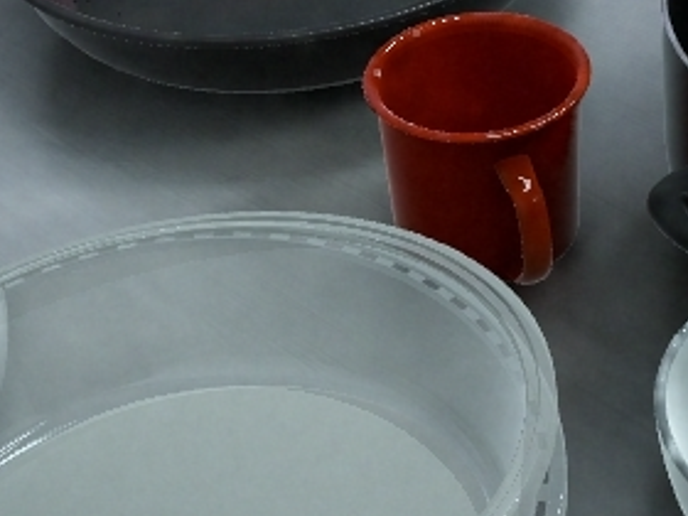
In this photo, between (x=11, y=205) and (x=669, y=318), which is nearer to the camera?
(x=669, y=318)

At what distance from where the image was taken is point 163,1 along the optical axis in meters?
0.891

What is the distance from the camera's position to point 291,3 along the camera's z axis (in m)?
0.875

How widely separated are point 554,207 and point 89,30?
24.1 cm

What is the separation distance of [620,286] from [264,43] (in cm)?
19.5

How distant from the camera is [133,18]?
88.2 centimetres

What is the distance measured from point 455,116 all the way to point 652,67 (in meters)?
0.125

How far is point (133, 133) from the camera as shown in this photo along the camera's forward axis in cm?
81.1

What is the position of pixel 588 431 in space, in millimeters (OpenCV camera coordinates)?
(91, 65, 630)

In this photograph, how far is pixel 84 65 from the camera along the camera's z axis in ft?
2.831

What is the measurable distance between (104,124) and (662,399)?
37.6cm

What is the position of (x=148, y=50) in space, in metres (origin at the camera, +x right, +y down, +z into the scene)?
(-0.090, -0.096, 0.780)

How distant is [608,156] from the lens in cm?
75.7

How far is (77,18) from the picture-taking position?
785 mm

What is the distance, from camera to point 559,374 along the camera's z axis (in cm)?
65.4

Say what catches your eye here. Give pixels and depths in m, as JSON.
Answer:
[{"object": "large clear plastic bowl", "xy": [121, 269], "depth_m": 0.646}, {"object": "red cup", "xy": [475, 121], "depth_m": 0.740}]
